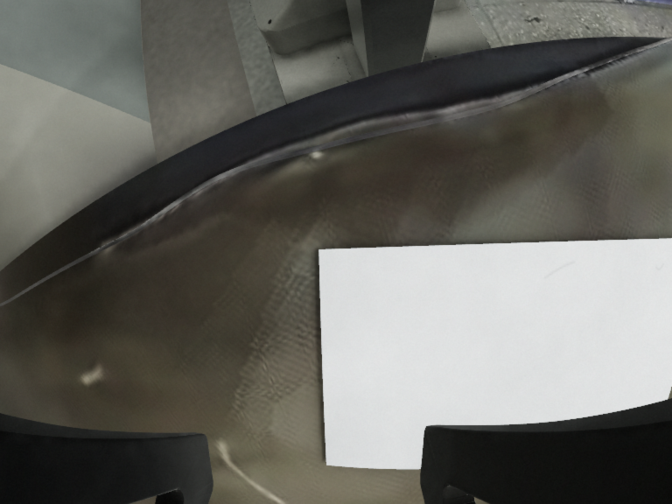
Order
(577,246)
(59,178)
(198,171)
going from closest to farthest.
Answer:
(577,246), (198,171), (59,178)

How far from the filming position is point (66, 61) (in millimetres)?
576

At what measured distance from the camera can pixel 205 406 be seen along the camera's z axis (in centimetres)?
11.3

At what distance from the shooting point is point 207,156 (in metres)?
0.119

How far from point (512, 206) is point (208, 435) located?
0.471 ft

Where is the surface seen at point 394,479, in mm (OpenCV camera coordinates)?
(23, 89, 105)

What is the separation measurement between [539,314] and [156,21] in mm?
1510

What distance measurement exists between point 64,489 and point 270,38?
752 millimetres

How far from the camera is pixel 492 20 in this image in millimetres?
798

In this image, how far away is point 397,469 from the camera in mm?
105

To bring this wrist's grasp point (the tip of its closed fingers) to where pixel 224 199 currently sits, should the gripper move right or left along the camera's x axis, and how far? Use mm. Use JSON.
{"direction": "left", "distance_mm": 34}

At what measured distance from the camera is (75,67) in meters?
0.613

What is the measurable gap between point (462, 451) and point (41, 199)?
803mm

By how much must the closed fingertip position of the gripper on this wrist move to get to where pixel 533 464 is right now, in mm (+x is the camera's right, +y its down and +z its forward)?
(23, -23, -34)

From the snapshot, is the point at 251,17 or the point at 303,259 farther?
the point at 251,17

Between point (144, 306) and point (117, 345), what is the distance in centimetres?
2.8

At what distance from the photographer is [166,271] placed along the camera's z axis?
0.364ft

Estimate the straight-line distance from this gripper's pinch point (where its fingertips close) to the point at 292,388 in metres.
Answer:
0.052

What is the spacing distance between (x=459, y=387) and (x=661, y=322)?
3.72 inches

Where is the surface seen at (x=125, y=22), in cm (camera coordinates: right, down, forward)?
(-81.2, -88.7, 85.6)

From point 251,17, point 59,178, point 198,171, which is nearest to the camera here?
point 198,171

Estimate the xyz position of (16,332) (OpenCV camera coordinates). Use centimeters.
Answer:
(-20.5, 5.2, 13.3)

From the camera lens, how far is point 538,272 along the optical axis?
91 mm

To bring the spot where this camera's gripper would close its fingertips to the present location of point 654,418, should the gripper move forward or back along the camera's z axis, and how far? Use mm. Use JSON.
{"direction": "back", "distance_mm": 44}

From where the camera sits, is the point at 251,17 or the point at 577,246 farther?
the point at 251,17

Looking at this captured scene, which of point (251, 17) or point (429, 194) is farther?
point (251, 17)

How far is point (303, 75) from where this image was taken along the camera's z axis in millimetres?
661
